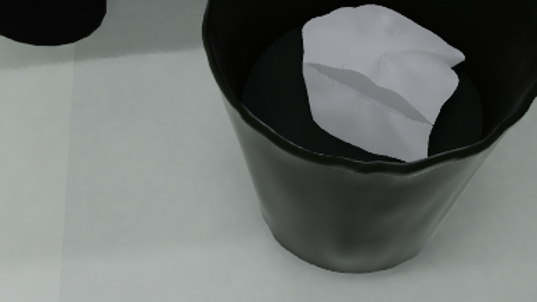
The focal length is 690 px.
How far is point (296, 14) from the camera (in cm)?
63.4
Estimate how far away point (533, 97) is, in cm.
45.2
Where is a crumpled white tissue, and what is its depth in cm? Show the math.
Pixel: (367, 74)
Endpoints: (303, 48), (441, 106)
Apparent span = sqrt((441 - 303)^2 + (106 - 48)^2) = 150 px
Real span: about 12.5 cm
Depth = focal length * real span / apparent span = 690 * 12.5 / 150 = 57.5 cm
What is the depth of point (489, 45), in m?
0.565
